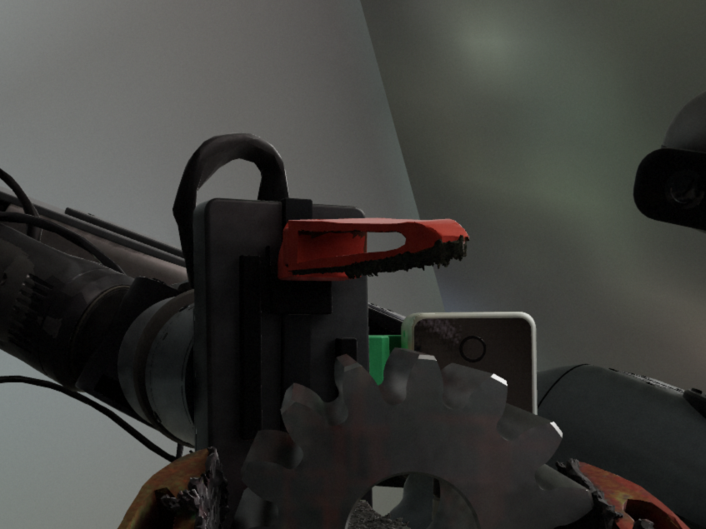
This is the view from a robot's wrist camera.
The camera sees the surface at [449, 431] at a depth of 0.085 metres.
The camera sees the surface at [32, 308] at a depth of 0.350 metres.
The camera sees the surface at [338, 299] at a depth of 0.225 metres.
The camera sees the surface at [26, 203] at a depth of 0.429 metres.
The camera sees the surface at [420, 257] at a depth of 0.150 metres.
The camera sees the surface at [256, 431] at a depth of 0.207 metres.
